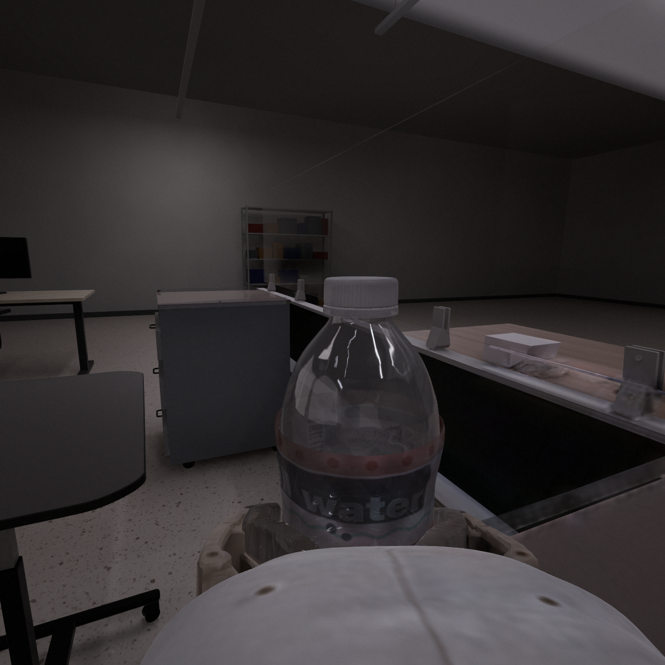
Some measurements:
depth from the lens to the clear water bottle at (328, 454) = 13.1 centimetres
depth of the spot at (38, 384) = 96.2 centimetres
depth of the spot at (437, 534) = 12.4 centimetres
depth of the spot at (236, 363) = 200.8 centimetres
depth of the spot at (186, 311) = 186.5 centimetres
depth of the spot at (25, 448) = 65.3 centimetres
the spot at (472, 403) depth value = 111.1 centimetres
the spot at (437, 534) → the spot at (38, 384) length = 112.4 centimetres
